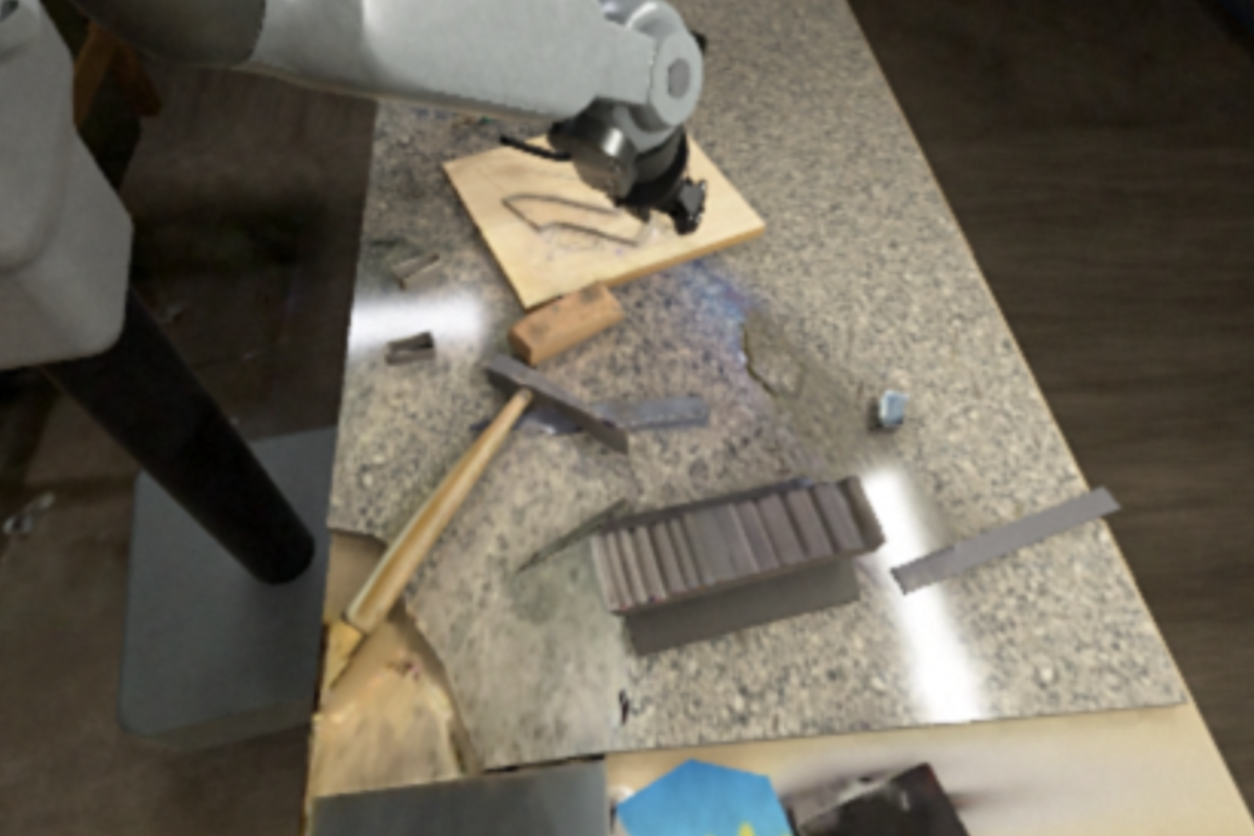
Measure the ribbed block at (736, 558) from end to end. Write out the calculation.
True size ≈ 24.7 cm
Opposite edges: (604, 593), (878, 522)
Size in pixels = √((878 − 604)² + (593 − 522)²) = 283 px
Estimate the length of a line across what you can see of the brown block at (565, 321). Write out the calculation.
True size ≈ 12.4 cm
Opposite edges: (515, 348), (613, 297)
Size in pixels = √((613 − 515)² + (348 − 297)²) = 110 px
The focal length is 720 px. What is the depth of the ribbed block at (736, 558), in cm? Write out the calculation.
Depth = focal length × true size / size in pixels = 720 × 24.7 / 283 = 62.8 cm
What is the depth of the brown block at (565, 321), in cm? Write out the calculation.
Depth = focal length × true size / size in pixels = 720 × 12.4 / 110 = 81.2 cm
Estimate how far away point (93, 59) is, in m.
2.112
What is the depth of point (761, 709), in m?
0.610
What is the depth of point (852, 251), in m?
0.904
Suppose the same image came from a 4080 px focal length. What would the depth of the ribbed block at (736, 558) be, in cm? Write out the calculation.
Depth = focal length × true size / size in pixels = 4080 × 24.7 / 283 = 356.1 cm
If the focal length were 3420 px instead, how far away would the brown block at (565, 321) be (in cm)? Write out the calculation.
Depth = focal length × true size / size in pixels = 3420 × 12.4 / 110 = 385.5 cm
